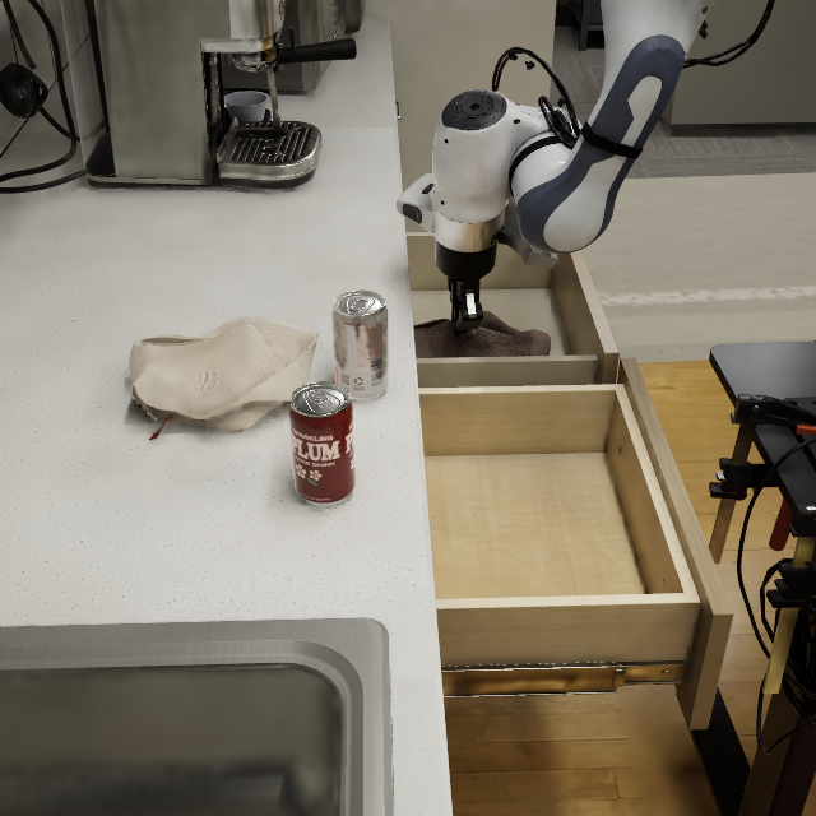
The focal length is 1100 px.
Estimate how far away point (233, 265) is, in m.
1.42
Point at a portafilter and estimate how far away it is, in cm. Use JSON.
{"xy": [346, 43], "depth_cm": 158.2}
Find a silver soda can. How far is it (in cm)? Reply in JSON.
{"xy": [367, 337], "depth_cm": 111.6}
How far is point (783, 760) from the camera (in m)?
1.42
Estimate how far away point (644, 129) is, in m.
1.10
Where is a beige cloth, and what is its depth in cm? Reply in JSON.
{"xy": [242, 385], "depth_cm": 109.9}
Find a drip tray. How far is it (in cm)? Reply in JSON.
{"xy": [287, 170], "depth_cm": 159.1}
